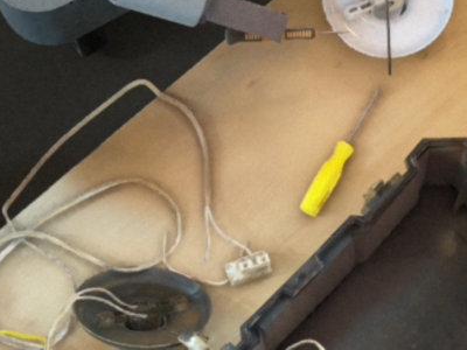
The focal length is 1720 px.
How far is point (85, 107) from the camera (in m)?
2.63
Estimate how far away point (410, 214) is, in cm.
183.7
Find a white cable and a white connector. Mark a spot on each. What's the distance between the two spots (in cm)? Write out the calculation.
White cable: pixel (13, 244), depth ≈ 179.3 cm
White connector: pixel (245, 270), depth ≈ 178.0 cm
Difference across the image ≈ 24.5 cm
Depth difference = 179.3 − 178.0 = 1.3 cm
Distance = √(difference across the image² + depth difference²) = √(24.5² + 1.3²) = 24.5 cm
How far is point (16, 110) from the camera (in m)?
2.62
